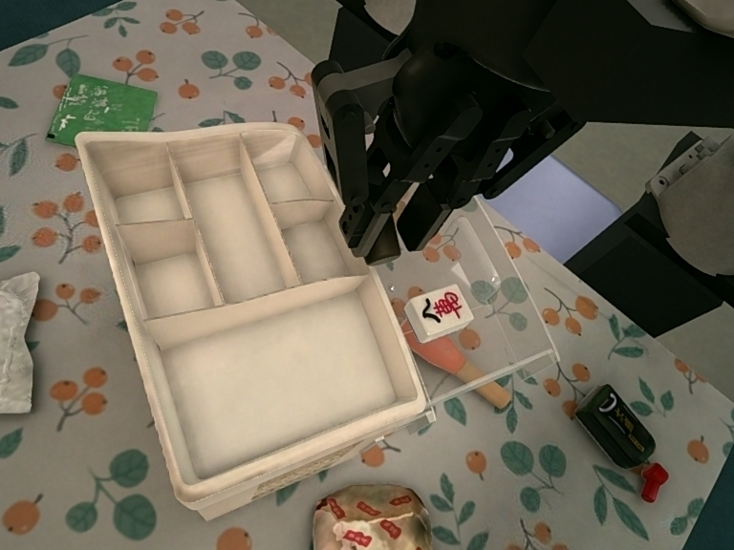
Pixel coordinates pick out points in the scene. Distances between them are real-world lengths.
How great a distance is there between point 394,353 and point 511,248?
1.180 ft

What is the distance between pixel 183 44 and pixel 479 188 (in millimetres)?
537

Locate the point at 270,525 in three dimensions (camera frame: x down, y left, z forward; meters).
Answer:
(0.211, 0.081, 0.457)

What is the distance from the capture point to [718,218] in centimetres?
62.5

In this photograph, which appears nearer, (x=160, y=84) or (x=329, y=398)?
(x=329, y=398)

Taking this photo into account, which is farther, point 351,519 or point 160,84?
point 160,84

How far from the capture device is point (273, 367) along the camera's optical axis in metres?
0.321

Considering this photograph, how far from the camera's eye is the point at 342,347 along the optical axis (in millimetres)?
336

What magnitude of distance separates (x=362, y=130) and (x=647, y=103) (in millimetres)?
98

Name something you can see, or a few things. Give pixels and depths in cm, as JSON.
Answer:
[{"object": "dark green bottle", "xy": [609, 433], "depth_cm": 53.3}, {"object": "mahjong tile", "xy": [450, 307], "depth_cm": 41.6}]

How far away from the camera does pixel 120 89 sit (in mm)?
609

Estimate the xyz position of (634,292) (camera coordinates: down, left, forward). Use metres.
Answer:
(0.025, -0.372, 0.756)

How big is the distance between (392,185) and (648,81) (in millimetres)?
123

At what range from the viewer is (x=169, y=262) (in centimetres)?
33.5

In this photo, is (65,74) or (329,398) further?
(65,74)

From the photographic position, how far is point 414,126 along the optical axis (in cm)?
21.2

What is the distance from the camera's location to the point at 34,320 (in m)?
0.486

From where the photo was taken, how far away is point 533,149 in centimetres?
25.6
